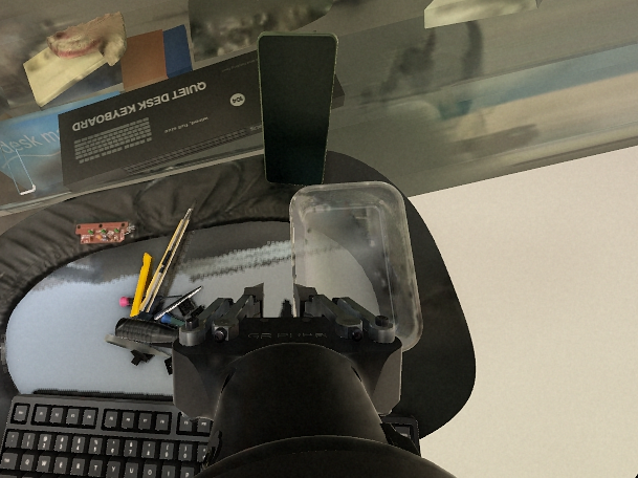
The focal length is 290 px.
[request] Give me the in-plane correction for aiming the gripper at the phone at (291, 153). (Unit: cm) Format: JSON Count left and up as positive.
[reply] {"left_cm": -1.9, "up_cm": 12.1}
[request] what sideways move puts the gripper in line with the dark wrinkled fabric at (18, 265) (cm)? Format: JSON Positive means left.
[reply] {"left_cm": 33.0}
[request] where's the red brown circuit board at (97, 235) from the tool tip, lateral vertical and depth
(Unit: cm) Format: JSON Use signs: + is left and up and forward.
[reply] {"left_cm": 22.5, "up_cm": 2.4, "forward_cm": 14.9}
[request] Is the gap between the fingertips and the yellow grey utility knife at (157, 278) smaller than 40 cm? Format: JSON
[reply] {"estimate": true}
[request] How far forward, along the gripper's axis, is the phone at (291, 153) from the tips of the jaws (cm)? Format: JSON
[reply] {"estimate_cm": 11.0}
[request] What's the left-right, up-down, front-back correction to get the jaws on the spot at (67, 238) (cm)? Format: JSON Count left and up and forward as positive.
[reply] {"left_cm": 26.9, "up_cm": 1.9, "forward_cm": 15.8}
[request] To get the tool pointing straight at the spot at (421, 370), which way do I go and by how much (cm)? Format: JSON Use signs: + is left and up.
[reply] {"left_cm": -14.8, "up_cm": -10.4}
[request] How far ahead along the tool axis is the dark wrinkled fabric at (18, 265) from the TCP (cm)? Format: JSON
[reply] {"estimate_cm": 15.3}
